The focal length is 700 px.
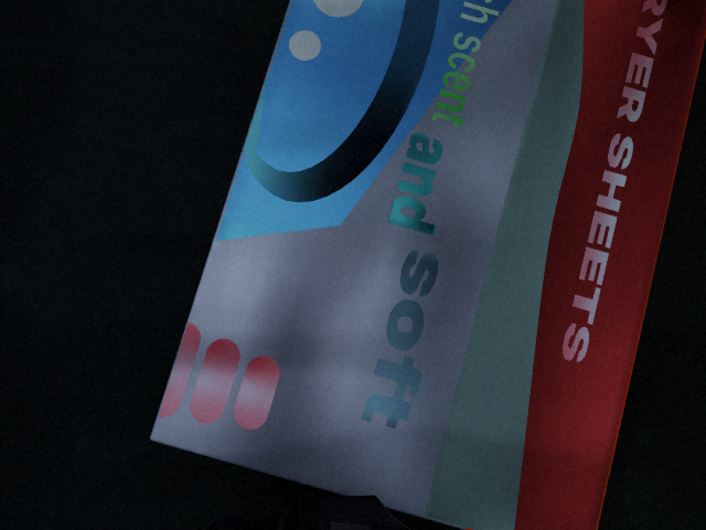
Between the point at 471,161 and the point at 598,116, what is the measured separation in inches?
1.02

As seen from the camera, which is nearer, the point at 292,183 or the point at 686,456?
the point at 292,183

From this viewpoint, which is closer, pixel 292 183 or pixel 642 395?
pixel 292 183

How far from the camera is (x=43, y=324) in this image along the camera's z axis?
0.657ft

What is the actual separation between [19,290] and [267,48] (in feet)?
0.338

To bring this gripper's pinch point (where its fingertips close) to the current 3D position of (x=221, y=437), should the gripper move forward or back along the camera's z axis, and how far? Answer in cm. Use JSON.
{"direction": "back", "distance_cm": 1.8}

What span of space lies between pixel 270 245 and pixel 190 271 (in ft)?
0.285

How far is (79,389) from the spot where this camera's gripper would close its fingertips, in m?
0.092

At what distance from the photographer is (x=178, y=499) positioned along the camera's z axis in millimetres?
197

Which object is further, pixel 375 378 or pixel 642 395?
pixel 642 395

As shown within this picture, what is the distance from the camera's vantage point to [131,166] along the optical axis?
20.8cm

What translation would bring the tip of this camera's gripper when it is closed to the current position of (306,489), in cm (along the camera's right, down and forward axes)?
(-0.5, 2.1, 6.2)

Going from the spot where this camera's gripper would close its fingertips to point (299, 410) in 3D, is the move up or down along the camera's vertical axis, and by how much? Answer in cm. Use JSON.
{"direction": "up", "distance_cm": 1.8}

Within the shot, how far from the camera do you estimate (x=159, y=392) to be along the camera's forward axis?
0.657 ft

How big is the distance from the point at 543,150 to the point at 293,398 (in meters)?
0.064

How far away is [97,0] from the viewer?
214 mm

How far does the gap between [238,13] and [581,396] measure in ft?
0.515

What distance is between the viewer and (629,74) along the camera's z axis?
133 millimetres

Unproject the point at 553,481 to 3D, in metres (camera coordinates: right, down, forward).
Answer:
(0.035, 0.038, 0.122)

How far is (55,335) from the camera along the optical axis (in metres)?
0.200

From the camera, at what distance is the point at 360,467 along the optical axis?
0.120 metres

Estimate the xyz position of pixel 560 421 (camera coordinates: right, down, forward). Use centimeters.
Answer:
(3.7, 2.8, 12.3)

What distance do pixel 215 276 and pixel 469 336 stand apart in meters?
0.046

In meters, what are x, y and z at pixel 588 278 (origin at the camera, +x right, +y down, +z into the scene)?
(0.043, 0.003, 0.127)

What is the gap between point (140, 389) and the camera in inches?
7.87
